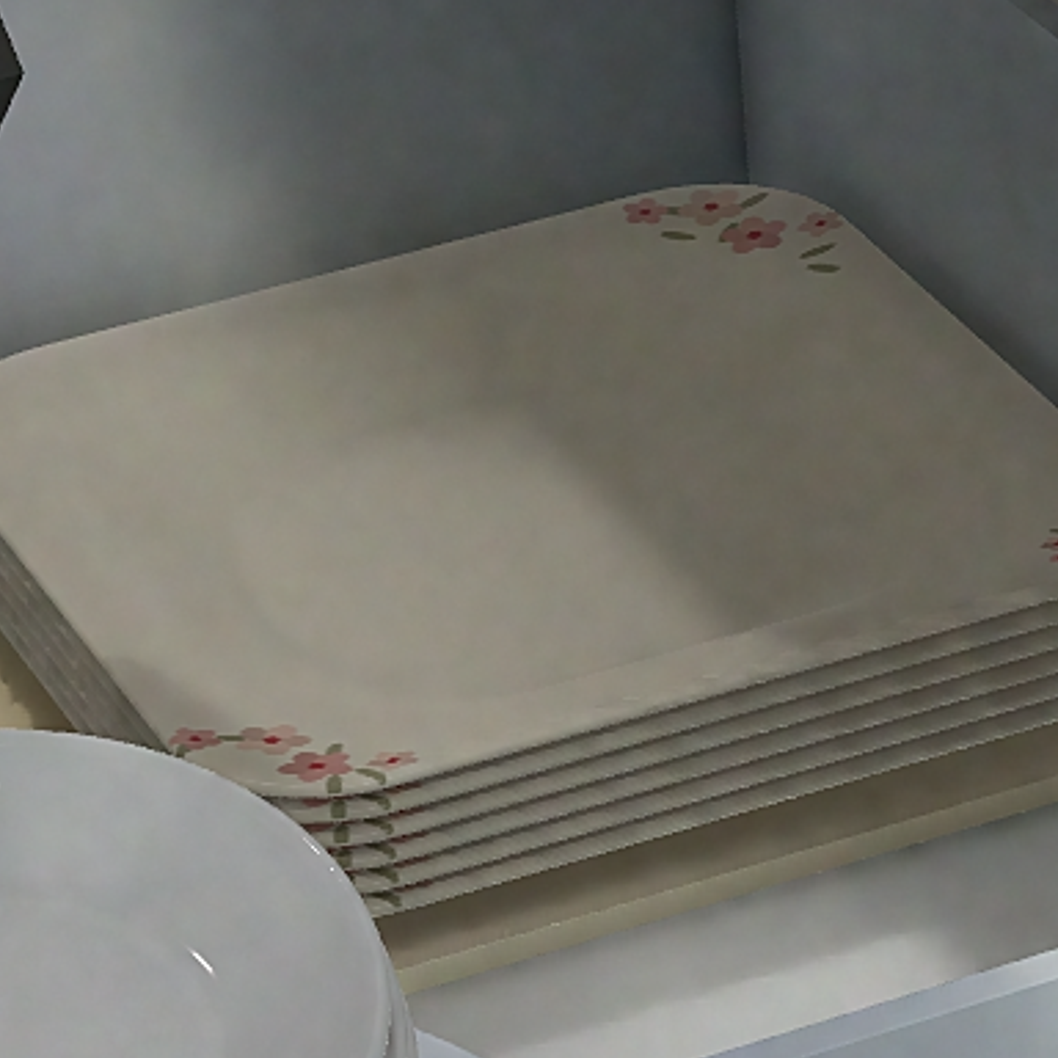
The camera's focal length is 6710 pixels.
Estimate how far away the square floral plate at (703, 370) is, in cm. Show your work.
True size ≈ 23.8 cm
Edge pixels: (58, 606), (1008, 365)
Size in the image = √((1008 - 58)² + (606 - 365)²) = 980 px
Depth = focal length · true size / size in the image = 6710 · 23.8 / 980 = 163.0 cm
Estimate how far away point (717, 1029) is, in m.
1.479
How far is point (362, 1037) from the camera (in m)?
1.317
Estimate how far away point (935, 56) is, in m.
1.617
